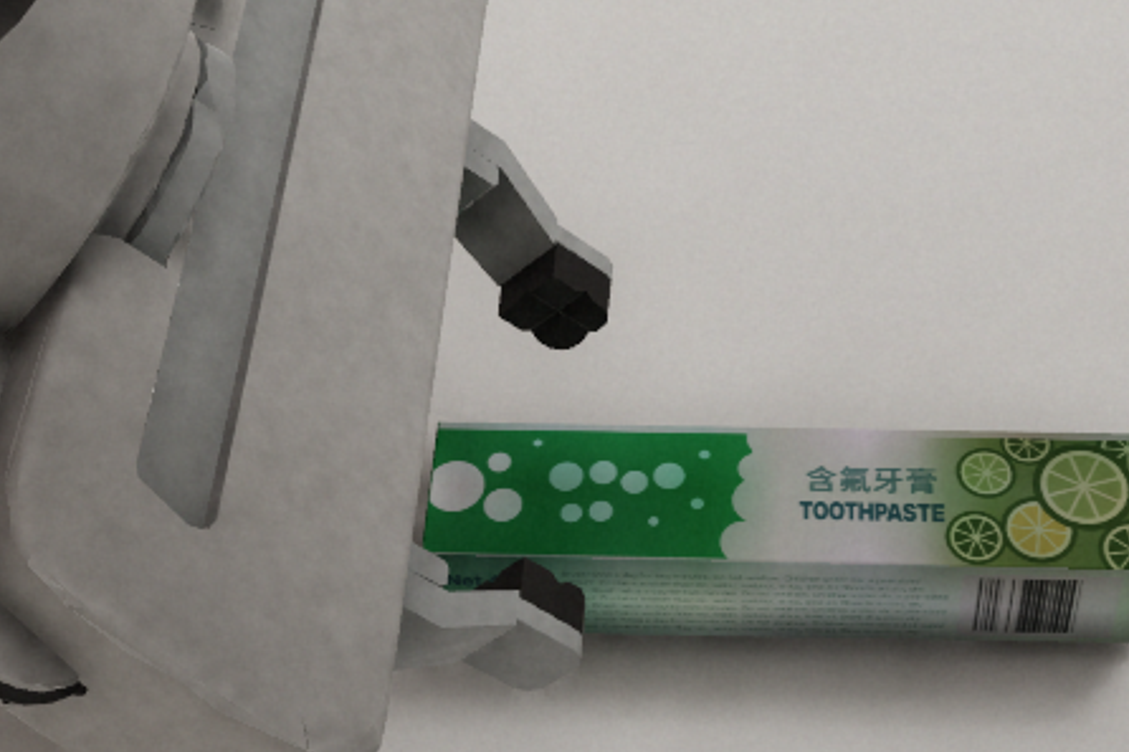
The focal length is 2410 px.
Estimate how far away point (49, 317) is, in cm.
38.3
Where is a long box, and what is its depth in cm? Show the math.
Position in the image: (697, 512)
Endpoints: (785, 637), (789, 428)
Span in pixels = √((789 - 785)² + (637 - 428)²) = 209 px
Physical span ≈ 4.2 cm
Depth = focal length × physical span / span in pixels = 2410 × 4.2 / 209 = 48.4 cm
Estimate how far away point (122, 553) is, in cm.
36.7
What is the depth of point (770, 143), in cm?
58.1
